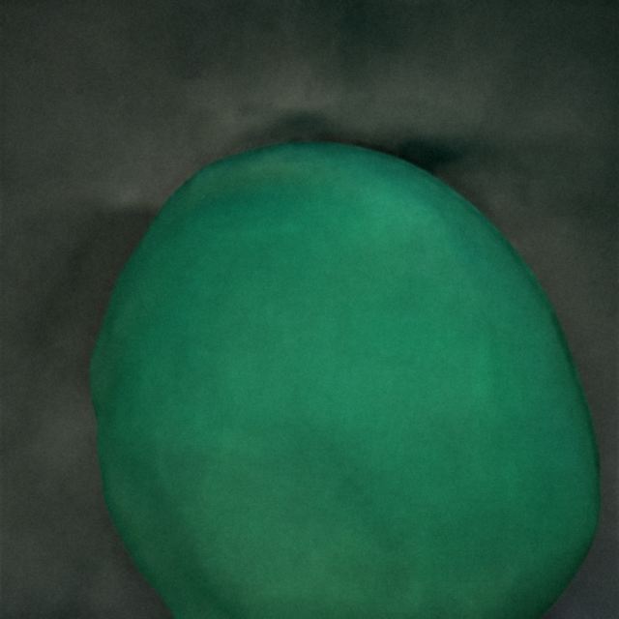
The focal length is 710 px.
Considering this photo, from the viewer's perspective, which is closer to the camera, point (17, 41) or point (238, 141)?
point (17, 41)

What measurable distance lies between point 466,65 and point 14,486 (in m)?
0.094

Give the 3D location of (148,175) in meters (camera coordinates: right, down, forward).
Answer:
(-0.026, -0.022, 0.114)

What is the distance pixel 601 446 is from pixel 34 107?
0.100 m

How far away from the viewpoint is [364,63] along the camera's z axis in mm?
110

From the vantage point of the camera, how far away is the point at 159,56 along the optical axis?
105 mm

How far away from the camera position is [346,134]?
0.385 ft

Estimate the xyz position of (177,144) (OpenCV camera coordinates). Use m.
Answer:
(-0.021, -0.026, 0.114)

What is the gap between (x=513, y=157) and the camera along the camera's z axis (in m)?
0.113

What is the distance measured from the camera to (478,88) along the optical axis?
109 mm

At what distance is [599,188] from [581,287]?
16 millimetres

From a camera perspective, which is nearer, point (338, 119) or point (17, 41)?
point (17, 41)

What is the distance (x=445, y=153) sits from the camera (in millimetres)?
116

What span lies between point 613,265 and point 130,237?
3.04 inches

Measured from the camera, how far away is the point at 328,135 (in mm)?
118

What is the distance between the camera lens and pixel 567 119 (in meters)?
0.107

